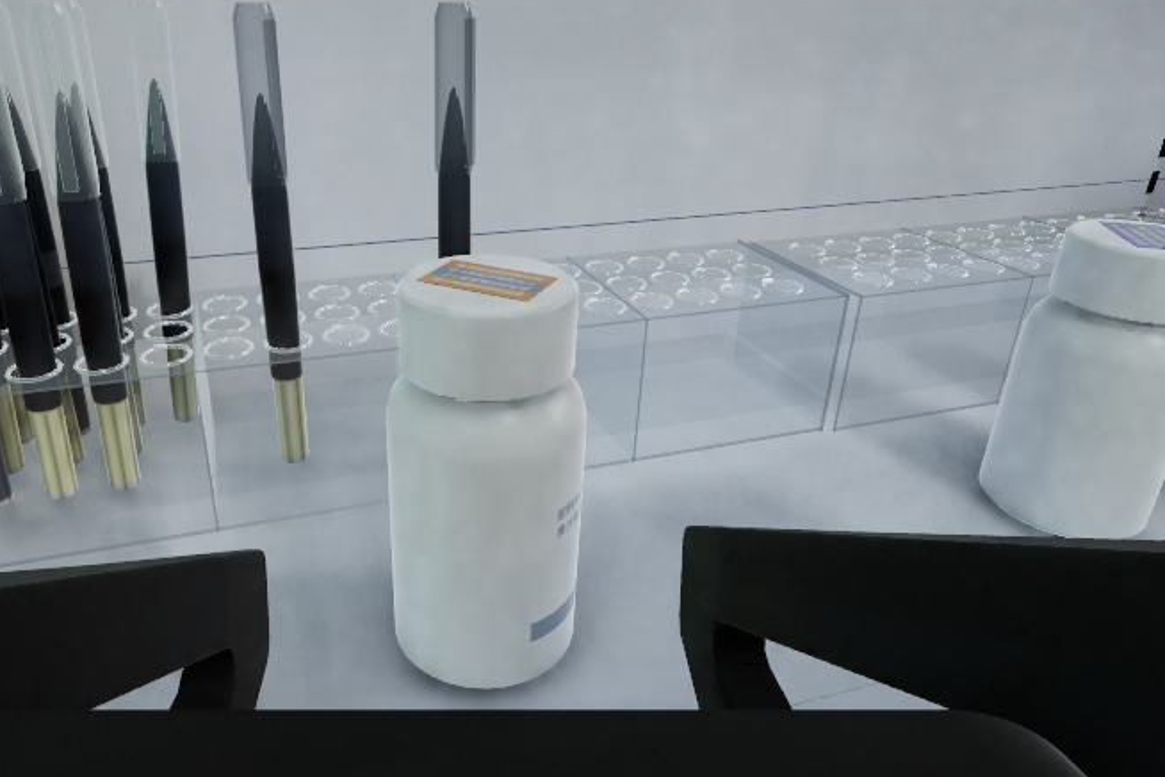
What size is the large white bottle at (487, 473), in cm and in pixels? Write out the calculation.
Physical size ≈ 10.0 cm
Endpoints: (487, 255), (487, 687)
Size in the image = 687 − 255 = 432 px
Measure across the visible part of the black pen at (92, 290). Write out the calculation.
Physical size ≈ 4.7 cm
Endpoints: (77, 201), (106, 368)
Size in the image = √((106 − 77)² + (368 − 201)²) = 169 px
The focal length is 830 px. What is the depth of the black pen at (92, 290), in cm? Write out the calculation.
Depth = focal length × physical size / size in the image = 830 × 4.7 / 169 = 23.1 cm
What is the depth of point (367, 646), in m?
0.21
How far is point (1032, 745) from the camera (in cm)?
2.6
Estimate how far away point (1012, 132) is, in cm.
49.6
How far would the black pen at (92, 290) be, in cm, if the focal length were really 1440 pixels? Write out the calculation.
Depth = focal length × physical size / size in the image = 1440 × 4.7 / 169 = 40.0 cm
